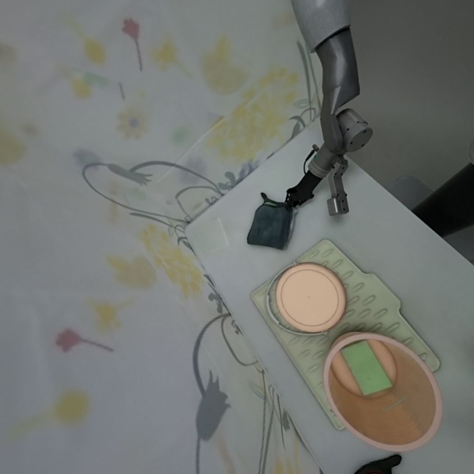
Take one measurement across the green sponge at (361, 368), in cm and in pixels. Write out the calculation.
True span ≈ 7.0 cm
Edge pixels: (352, 374), (378, 360)
Apparent span = √((378 − 352)² + (374 − 360)²) = 30 px
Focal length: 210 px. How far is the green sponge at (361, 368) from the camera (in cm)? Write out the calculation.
Depth = focal length × true span / apparent span = 210 × 7.0 / 30 = 49.0 cm
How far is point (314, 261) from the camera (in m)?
0.639
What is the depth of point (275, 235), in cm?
67.2
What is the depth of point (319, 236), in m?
0.656
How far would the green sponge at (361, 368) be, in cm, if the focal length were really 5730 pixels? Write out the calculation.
Depth = focal length × true span / apparent span = 5730 × 7.0 / 30 = 1337.0 cm
